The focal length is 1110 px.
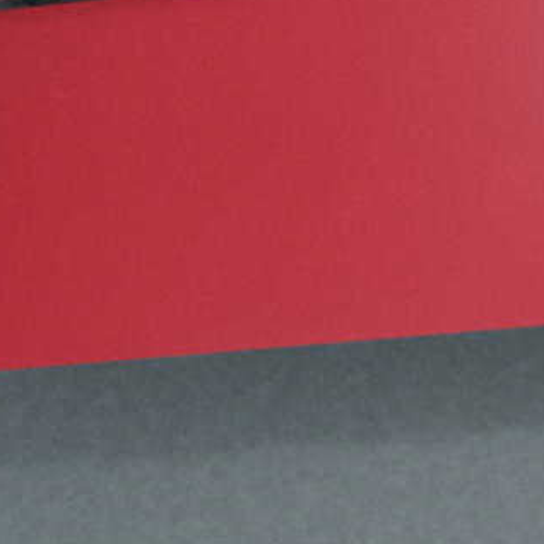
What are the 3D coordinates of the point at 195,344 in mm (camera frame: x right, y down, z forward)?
(-127, 120, 1879)

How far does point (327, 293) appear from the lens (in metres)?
1.86

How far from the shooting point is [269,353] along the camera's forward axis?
101.78 inches

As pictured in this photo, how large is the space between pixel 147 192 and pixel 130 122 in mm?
125

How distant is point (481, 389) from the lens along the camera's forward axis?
2.54 meters

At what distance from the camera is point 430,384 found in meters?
2.55

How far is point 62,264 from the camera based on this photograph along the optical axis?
1.90 meters

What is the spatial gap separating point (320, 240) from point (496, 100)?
1.229ft

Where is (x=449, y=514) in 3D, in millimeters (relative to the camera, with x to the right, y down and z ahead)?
(395, 536, 2543)

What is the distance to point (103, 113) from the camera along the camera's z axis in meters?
1.90

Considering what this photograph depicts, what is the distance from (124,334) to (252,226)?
28.2 cm

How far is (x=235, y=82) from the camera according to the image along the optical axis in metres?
1.87

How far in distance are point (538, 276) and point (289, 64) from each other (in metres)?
0.54

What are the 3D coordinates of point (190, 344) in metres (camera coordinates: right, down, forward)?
(-0.136, 0.120, 1.880)

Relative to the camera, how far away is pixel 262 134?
1.87 meters

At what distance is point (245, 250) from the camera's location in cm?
187.1

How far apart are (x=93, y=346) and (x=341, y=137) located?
1.789 ft
